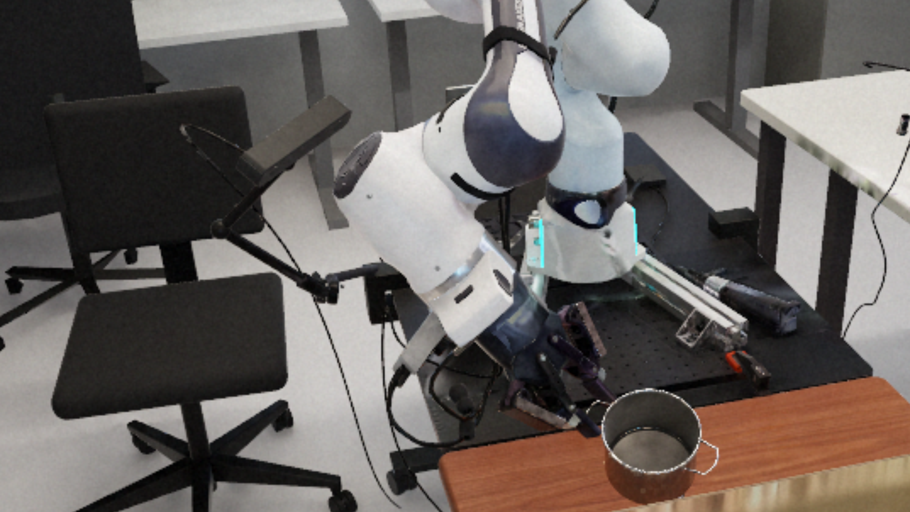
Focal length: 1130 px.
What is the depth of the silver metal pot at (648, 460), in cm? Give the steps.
True span ≈ 9.9 cm
Edge pixels: (605, 460), (701, 429)
Span in the image = √((701 - 605)² + (460 - 429)²) = 101 px
Distance = focal length · true span / span in the image = 1130 · 9.9 / 101 = 110.8 cm
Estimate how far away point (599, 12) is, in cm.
147.7
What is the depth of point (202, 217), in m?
2.471
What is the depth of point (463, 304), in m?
0.996
